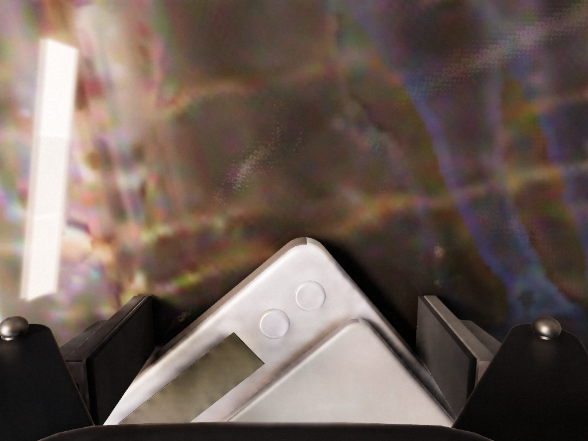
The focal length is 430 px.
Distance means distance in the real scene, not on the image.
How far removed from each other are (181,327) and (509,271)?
9.7 cm

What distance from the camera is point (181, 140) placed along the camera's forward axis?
0.384ft

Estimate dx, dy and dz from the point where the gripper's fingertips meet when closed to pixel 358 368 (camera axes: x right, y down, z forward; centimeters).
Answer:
(1.9, 1.0, -2.3)

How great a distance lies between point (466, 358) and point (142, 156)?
0.09 metres

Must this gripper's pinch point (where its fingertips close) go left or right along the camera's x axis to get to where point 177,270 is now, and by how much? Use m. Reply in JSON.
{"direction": "left", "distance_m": 0.031}

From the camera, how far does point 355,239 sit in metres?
0.12

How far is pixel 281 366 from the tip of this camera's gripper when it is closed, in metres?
0.02

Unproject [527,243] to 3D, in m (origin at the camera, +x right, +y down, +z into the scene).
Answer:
(0.067, 0.007, 0.123)

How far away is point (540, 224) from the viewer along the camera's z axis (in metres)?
0.12

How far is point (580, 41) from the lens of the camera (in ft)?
0.37

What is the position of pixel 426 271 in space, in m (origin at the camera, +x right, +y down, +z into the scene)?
(0.038, 0.015, 0.124)

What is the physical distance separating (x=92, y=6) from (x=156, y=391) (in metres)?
0.10

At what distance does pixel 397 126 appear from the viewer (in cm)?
11.7

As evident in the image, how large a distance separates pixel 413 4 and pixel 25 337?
116mm

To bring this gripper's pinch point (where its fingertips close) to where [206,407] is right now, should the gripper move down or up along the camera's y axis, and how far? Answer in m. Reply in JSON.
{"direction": "down", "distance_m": 0.023}

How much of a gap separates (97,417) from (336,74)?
9.9 centimetres

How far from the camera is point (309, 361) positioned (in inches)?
4.32

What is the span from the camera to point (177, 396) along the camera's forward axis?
0.382ft

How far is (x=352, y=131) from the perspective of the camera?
117 millimetres

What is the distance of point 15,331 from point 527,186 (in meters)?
0.13

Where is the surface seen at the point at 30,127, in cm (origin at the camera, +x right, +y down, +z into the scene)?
(-7.1, -2.5, 11.6)

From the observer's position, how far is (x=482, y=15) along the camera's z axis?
11.2 cm
